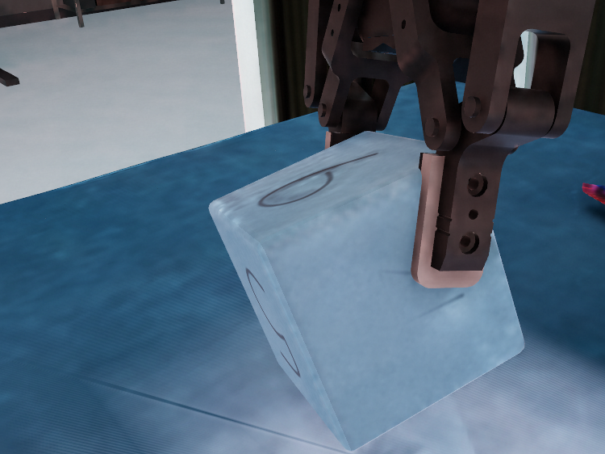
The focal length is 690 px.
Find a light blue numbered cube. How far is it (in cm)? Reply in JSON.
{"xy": [408, 336], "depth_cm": 20.4}
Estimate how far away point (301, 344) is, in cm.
19.3
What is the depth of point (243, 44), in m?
1.233
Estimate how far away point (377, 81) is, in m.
0.259
